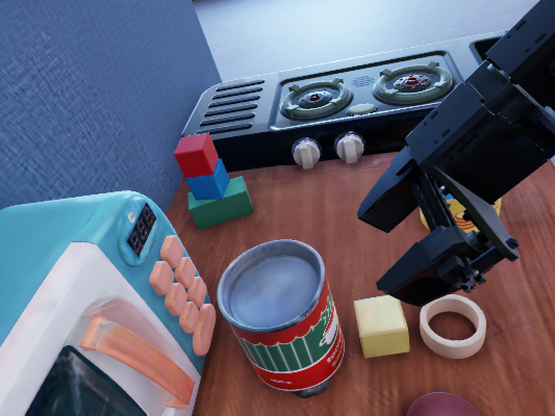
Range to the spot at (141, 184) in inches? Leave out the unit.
17.1

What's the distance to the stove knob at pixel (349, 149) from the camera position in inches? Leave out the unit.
17.2

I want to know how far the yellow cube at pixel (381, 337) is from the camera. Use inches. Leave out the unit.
10.4

